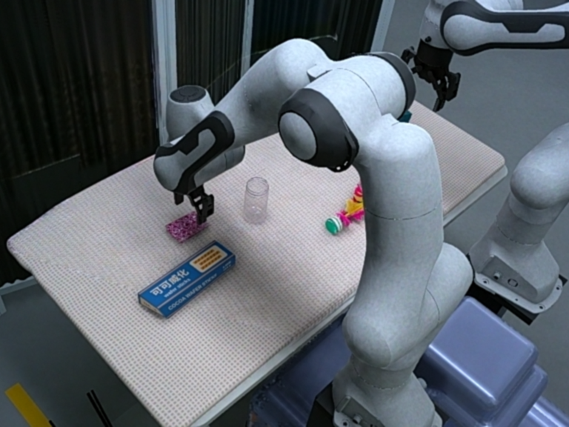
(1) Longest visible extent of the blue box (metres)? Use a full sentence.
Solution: Measured end to end, the blue box is approximately 0.22 m.
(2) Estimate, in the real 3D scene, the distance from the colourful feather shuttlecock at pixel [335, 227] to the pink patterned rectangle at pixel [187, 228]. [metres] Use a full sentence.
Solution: The distance separating the colourful feather shuttlecock at pixel [335, 227] and the pink patterned rectangle at pixel [187, 228] is roughly 0.35 m.
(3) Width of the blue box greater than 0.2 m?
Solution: nope
